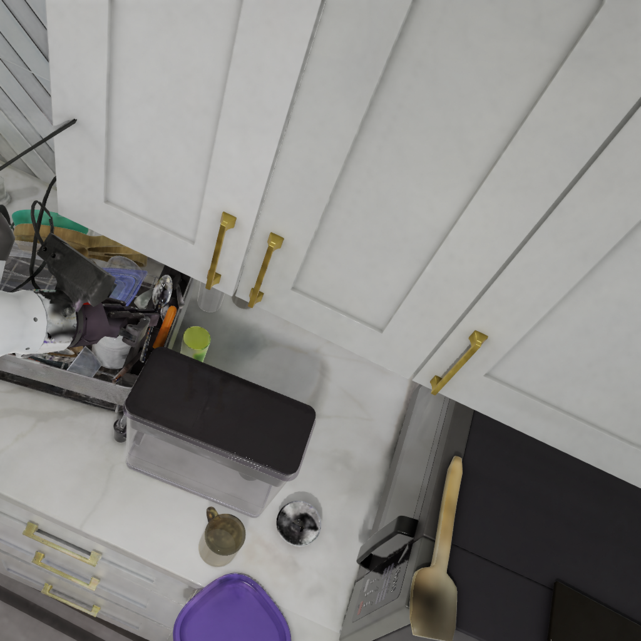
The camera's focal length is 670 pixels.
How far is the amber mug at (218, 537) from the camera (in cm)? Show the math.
Real size ~ 7.2 cm
Opposite edges: (202, 534), (243, 543)
Size in pixels = sqrt((243 - 202)**2 + (543 - 534)**2) = 42 px
Depth = focal length * real size / size in pixels = 670 * 7.2 / 42 = 114.9 cm
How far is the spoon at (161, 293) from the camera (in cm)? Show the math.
Real size ~ 6.8 cm
Opposite edges: (155, 312), (168, 274)
Size in pixels = sqrt((168 - 155)**2 + (312 - 274)**2) = 40 px
Depth = focal length * real size / size in pixels = 670 * 6.8 / 40 = 113.9 cm
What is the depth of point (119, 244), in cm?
124.4
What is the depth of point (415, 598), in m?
0.897
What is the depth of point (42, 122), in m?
1.370
